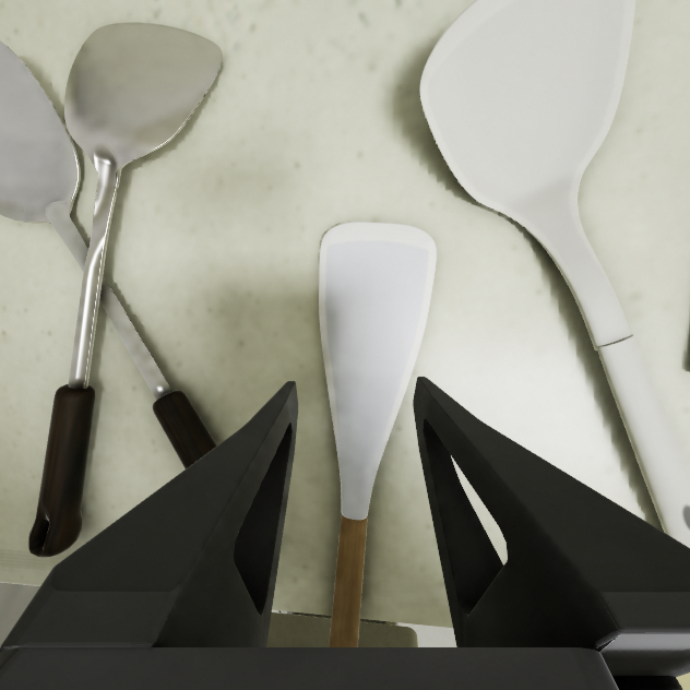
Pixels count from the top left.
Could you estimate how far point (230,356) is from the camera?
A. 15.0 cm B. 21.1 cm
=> B
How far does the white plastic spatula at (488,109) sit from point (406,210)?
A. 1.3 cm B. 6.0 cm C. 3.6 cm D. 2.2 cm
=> B
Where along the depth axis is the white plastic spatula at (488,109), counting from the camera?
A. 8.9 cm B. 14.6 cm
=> B
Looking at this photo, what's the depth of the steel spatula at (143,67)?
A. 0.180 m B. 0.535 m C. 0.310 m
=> A
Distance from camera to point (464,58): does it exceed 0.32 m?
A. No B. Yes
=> A
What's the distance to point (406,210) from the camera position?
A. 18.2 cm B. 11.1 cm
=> A
